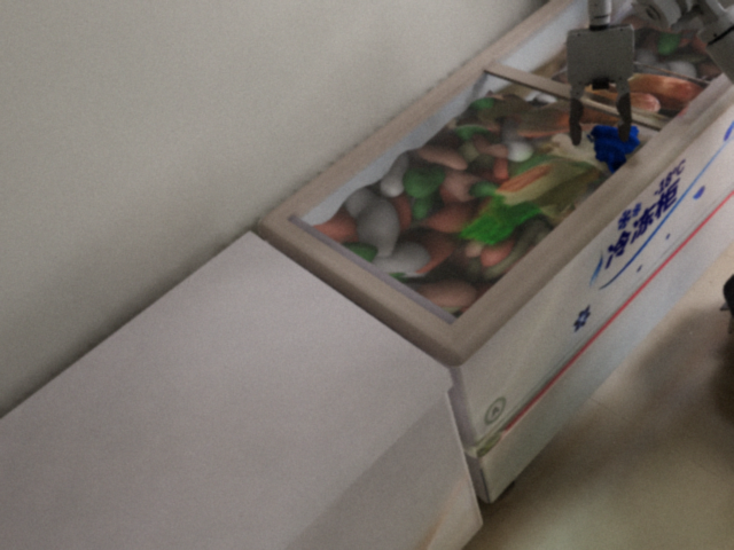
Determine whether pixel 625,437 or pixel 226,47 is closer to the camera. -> pixel 226,47
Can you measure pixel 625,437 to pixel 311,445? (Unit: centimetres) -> 121 centimetres
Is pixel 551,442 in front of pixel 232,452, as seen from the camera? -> no
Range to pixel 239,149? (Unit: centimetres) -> 200 centimetres
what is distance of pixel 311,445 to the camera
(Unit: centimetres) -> 151 centimetres
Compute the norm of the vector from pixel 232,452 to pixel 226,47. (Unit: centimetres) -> 100 centimetres
